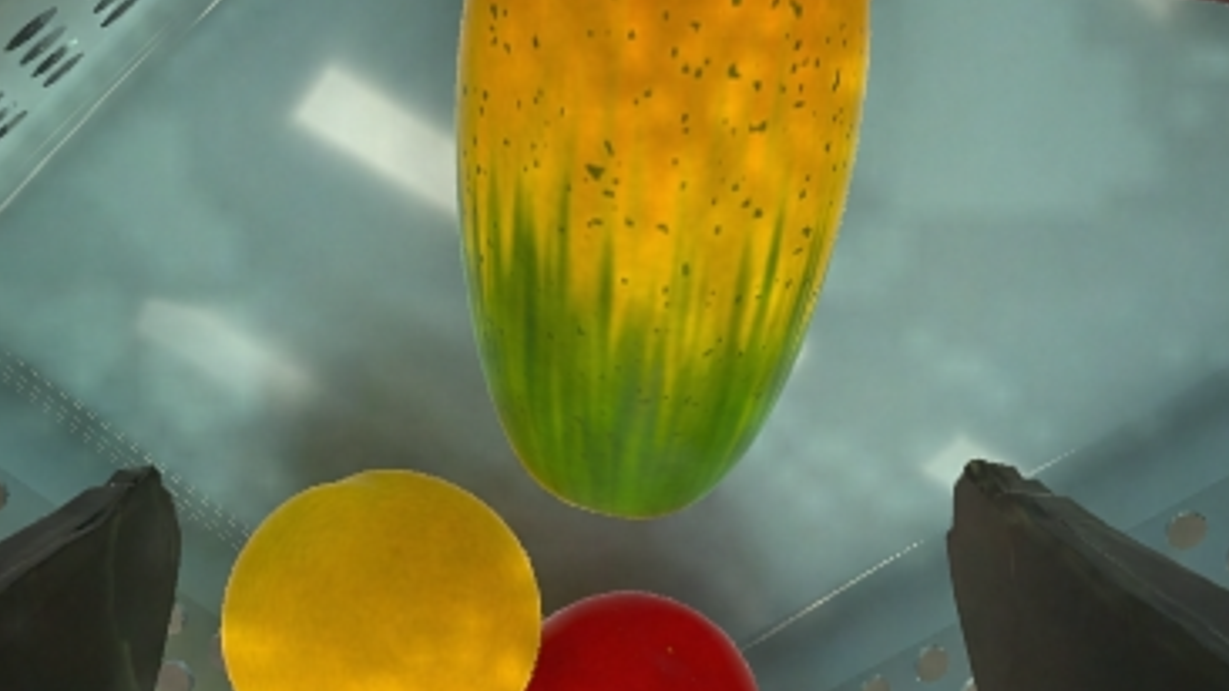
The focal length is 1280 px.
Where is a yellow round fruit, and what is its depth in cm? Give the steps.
Pixel: (377, 571)
Edges: (221, 623), (540, 623)
Apparent size = 540 - 221 = 319 px
Actual size ≈ 5.9 cm
Depth = focal length × actual size / apparent size = 1280 × 5.9 / 319 = 23.7 cm
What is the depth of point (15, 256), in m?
0.240
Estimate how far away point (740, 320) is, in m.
0.180
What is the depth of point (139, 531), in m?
0.137
